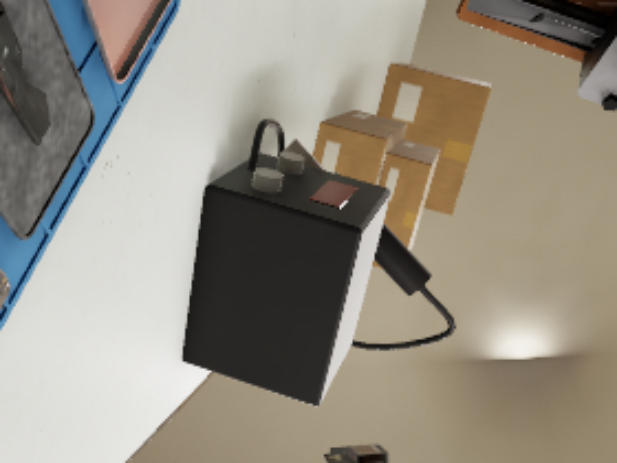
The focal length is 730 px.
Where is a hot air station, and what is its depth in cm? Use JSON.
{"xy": [269, 228], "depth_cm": 54.1}
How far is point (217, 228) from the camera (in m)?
0.554
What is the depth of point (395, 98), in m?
1.395
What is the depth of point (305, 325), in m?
0.566
